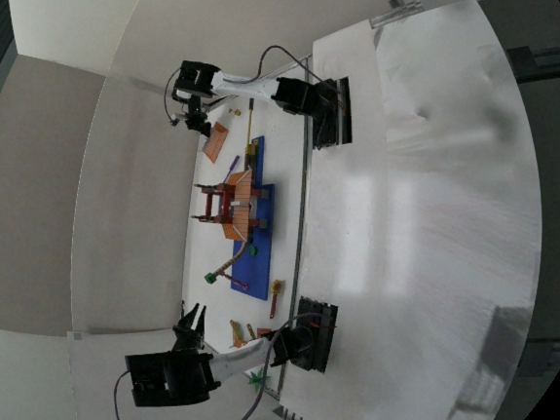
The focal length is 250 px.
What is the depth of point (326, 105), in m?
0.605
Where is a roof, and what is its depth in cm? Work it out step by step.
Position in the image: (211, 144)
Endpoints: (207, 155), (221, 125)
Size in the image = √((221 - 207)² + (155 - 125)²) = 33 px
Actual size ≈ 15.9 cm
Depth = focal length × actual size / size in the image = 250 × 15.9 / 33 = 120.5 cm
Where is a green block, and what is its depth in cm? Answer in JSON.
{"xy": [211, 276], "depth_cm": 69.5}
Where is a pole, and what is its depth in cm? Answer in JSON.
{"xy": [250, 149], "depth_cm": 84.7}
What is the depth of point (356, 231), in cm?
53.8
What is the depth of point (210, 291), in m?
0.968
